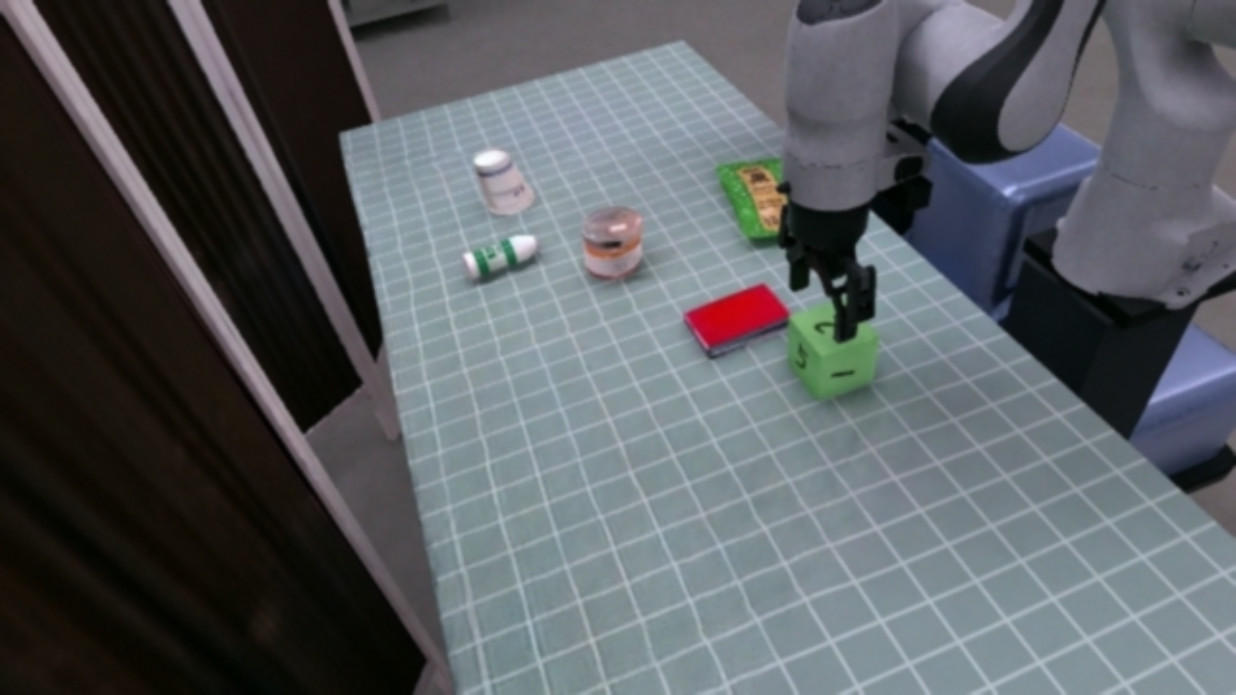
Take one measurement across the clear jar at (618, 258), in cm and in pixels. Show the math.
True size ≈ 7.5 cm
Opposite edges: (585, 262), (640, 256)
Size in the image = √((640 - 585)² + (262 - 256)²) = 55 px
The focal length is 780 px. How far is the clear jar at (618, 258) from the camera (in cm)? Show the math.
Depth = focal length · true size / size in the image = 780 · 7.5 / 55 = 106.4 cm
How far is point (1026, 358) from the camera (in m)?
0.876
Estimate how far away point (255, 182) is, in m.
1.384
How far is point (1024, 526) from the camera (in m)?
0.729
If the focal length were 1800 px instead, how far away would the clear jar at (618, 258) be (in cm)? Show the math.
Depth = focal length · true size / size in the image = 1800 · 7.5 / 55 = 245.5 cm
